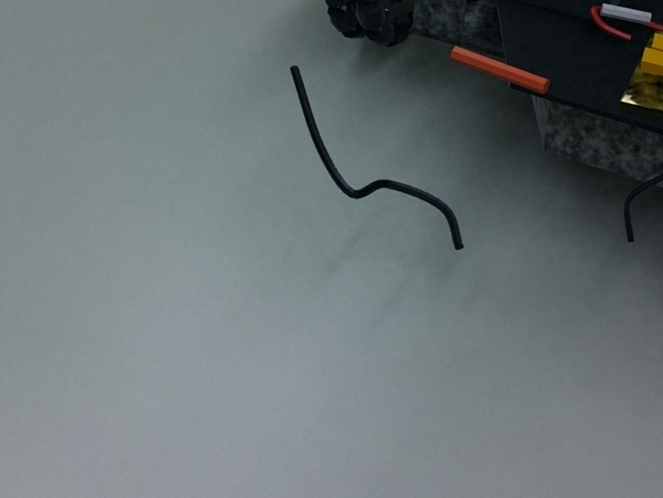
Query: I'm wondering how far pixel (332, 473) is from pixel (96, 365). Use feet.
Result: roughly 0.6 feet
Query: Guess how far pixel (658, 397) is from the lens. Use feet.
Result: 3.9 feet.
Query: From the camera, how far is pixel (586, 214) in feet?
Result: Approximately 4.4 feet.
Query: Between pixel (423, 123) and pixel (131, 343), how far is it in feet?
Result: ~1.0 feet
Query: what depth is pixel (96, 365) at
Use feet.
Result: That's 4.0 feet.
